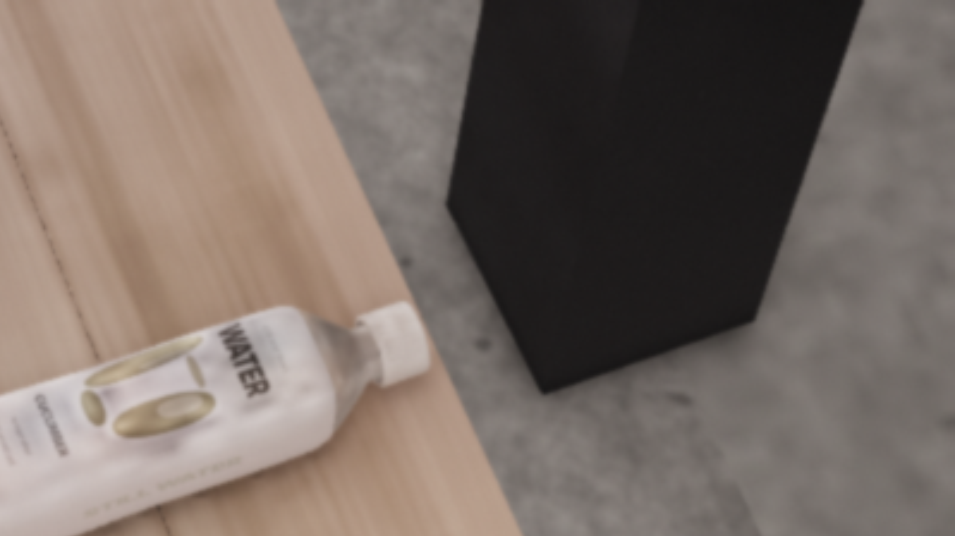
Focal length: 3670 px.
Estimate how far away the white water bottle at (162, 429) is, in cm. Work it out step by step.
Actual size ≈ 6.6 cm
Opposite edges: (136, 352), (184, 495)
Size in pixels = √((184 - 136)² + (495 - 352)²) = 151 px
Depth = focal length · actual size / size in pixels = 3670 · 6.6 / 151 = 160.4 cm
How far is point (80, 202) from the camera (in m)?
1.679
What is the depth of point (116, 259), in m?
1.666
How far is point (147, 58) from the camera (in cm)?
171.9
